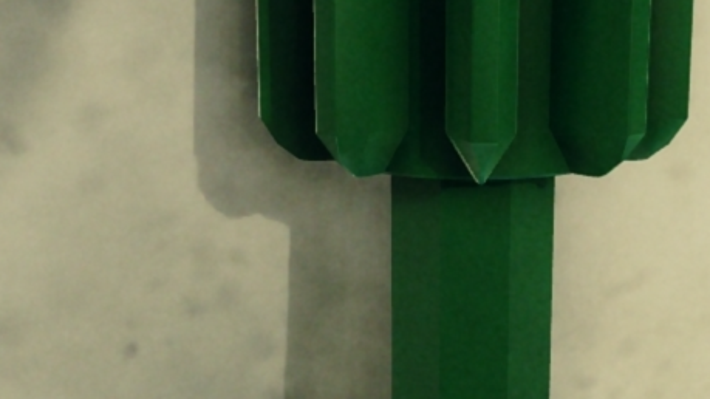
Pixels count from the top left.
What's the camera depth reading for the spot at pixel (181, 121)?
Around 13.2 cm.
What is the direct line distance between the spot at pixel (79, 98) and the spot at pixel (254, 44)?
Around 2.0 cm.
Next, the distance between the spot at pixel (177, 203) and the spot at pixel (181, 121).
Around 1.0 cm.
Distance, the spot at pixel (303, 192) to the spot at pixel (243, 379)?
Around 2.5 cm.
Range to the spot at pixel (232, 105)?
Around 13.4 cm.
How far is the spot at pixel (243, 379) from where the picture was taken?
Around 14.5 cm.
